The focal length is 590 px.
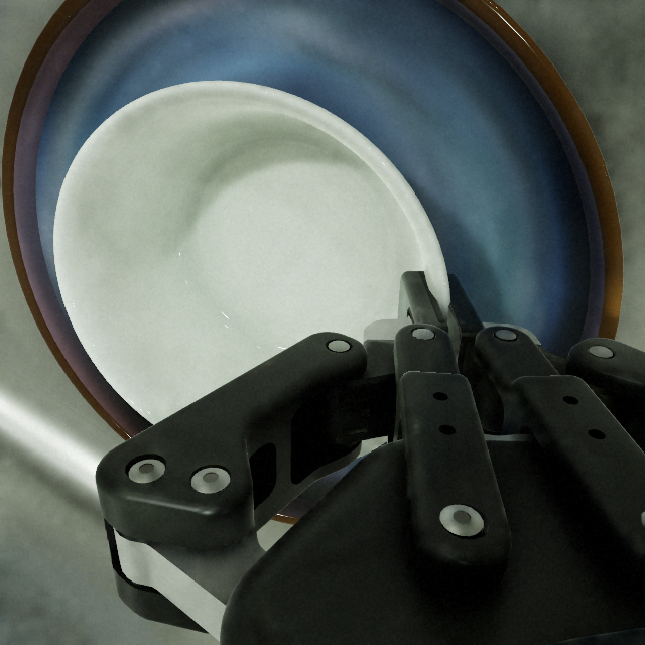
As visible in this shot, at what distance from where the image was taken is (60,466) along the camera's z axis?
11.78 inches

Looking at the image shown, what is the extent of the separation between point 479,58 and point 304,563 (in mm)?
146

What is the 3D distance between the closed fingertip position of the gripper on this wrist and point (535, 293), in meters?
0.051

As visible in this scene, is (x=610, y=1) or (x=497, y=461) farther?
(x=610, y=1)

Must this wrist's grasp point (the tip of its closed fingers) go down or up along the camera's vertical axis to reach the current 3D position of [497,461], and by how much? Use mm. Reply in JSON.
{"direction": "down", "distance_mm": 27}

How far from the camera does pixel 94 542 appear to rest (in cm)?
28.7

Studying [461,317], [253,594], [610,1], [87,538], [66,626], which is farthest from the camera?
[87,538]

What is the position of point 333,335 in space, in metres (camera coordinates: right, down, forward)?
(0.002, 0.003, 0.125)

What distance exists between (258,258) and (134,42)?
0.081 metres

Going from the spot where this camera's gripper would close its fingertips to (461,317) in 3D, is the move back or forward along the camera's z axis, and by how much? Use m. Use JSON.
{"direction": "back", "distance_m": 0.032}

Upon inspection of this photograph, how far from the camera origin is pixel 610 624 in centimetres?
6.8

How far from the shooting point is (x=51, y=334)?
24.4cm

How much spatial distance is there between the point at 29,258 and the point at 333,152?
0.431ft

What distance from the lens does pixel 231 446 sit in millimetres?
92

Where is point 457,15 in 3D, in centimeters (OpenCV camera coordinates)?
(3.6, -8.2, 15.8)

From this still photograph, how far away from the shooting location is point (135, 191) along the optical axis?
7.26 inches

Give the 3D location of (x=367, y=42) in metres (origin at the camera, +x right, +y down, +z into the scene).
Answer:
(0.014, -0.085, 0.179)

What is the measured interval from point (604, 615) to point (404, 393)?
0.042 meters

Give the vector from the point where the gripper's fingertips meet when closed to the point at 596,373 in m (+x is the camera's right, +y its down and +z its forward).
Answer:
(0.024, 0.016, -0.055)

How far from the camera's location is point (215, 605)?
0.078 meters

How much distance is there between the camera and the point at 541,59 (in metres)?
0.150

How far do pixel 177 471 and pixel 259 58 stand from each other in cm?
15.1

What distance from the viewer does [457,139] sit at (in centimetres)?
18.6

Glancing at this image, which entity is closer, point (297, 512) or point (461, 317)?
point (461, 317)

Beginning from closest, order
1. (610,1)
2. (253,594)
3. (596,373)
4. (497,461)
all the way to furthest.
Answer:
(253,594) < (497,461) < (596,373) < (610,1)

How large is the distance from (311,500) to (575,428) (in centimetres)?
18.4
